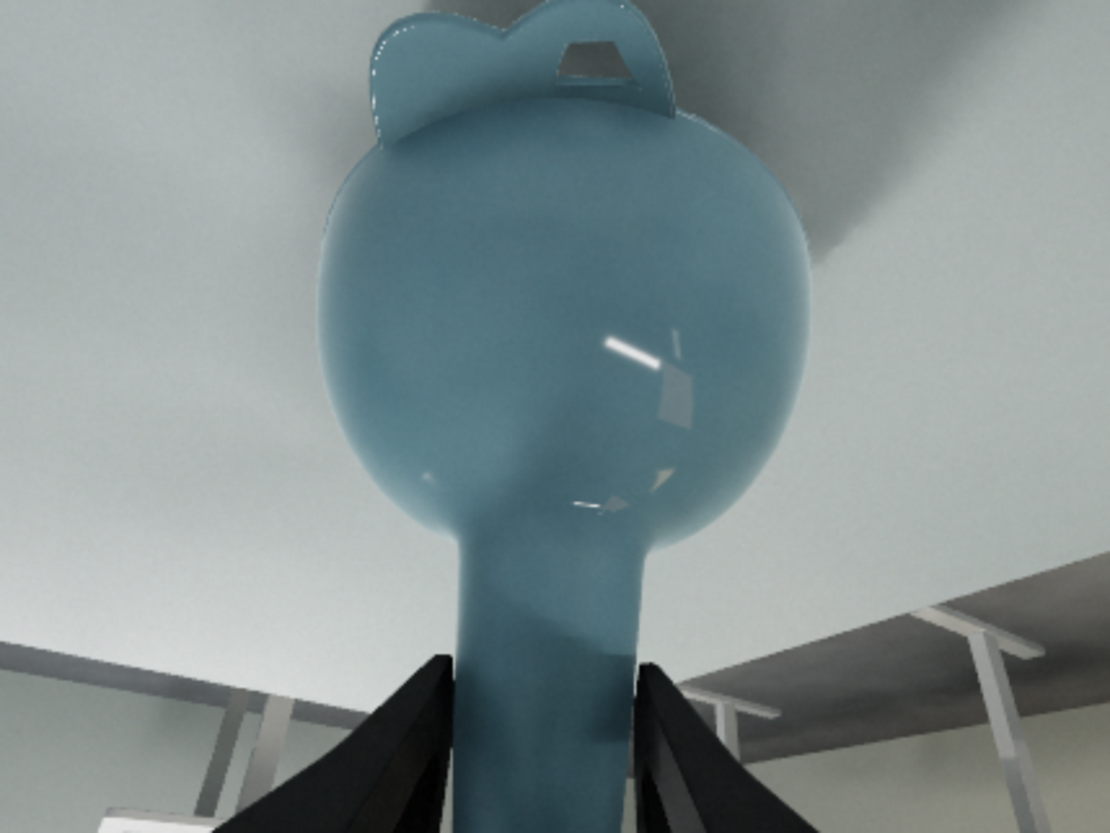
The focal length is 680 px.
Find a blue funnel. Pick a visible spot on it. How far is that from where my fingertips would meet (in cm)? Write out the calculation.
Where the fingertips would meet: at (544, 687), depth: about 11.3 cm
Blue funnel: at (593, 306), depth: about 9.5 cm
Forward = object depth - fingertip depth = 9.5 - 11.3 = -1.8 cm
Right of the fingertips: about 0.7 cm
Down from the fingertips: about -5.8 cm
Distance = sqrt(forward^2 + right^2 + down^2) = sqrt((-1.8)^2 + 0.7^2 + (-5.8)^2) = 6.1 cm
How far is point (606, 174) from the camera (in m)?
0.096
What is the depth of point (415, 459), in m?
0.111
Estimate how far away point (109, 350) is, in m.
0.207
